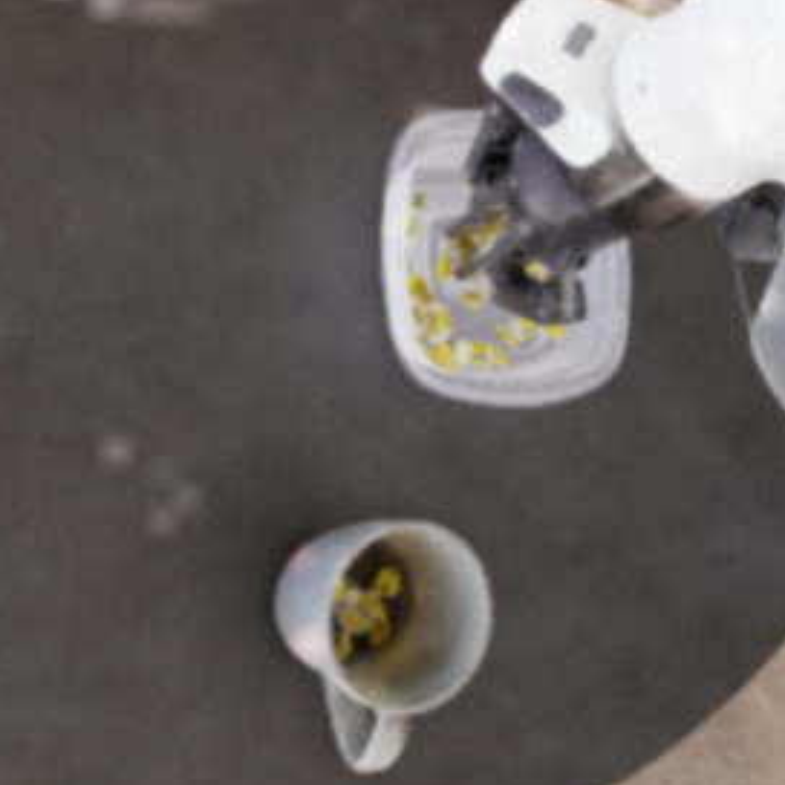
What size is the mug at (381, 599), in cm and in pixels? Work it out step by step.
Real span ≈ 9.8 cm
Endpoints: (343, 525), (436, 706)
Span in pixels = √((436 - 343)² + (706 - 525)²) = 203 px
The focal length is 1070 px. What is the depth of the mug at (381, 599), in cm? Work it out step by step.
Depth = focal length · real span / span in pixels = 1070 · 9.8 / 203 = 51.7 cm
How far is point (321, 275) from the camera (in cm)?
63.8
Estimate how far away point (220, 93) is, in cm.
62.5
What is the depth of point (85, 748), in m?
0.54
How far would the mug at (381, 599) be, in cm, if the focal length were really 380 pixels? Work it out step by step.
Depth = focal length · real span / span in pixels = 380 · 9.8 / 203 = 18.3 cm
